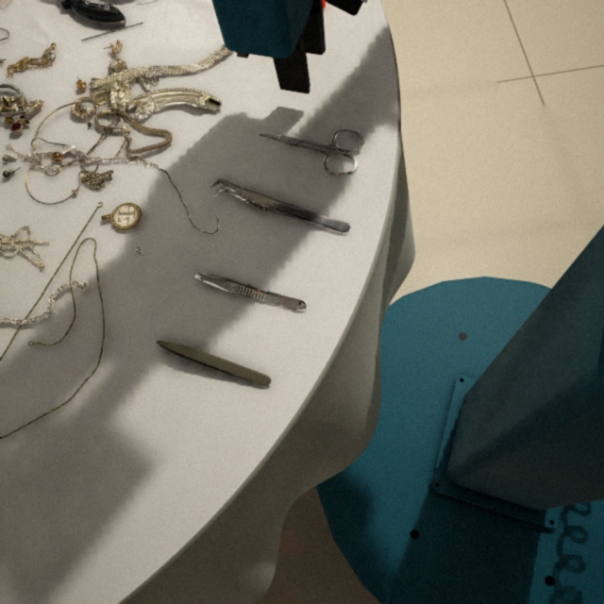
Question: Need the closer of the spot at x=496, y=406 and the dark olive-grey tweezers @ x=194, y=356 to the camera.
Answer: Comparing how far the spot at x=496, y=406 and the dark olive-grey tweezers @ x=194, y=356 are from the camera, the nearer is the dark olive-grey tweezers @ x=194, y=356.

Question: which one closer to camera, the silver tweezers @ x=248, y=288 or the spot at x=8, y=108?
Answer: Looking at the silver tweezers @ x=248, y=288 and the spot at x=8, y=108, what sits nearer the lens is the silver tweezers @ x=248, y=288.

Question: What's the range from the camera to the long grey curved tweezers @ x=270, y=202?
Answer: The estimated depth of the long grey curved tweezers @ x=270, y=202 from the camera is 45.9 centimetres.

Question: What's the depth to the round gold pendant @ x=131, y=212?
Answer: The round gold pendant @ x=131, y=212 is at a depth of 47.1 centimetres.

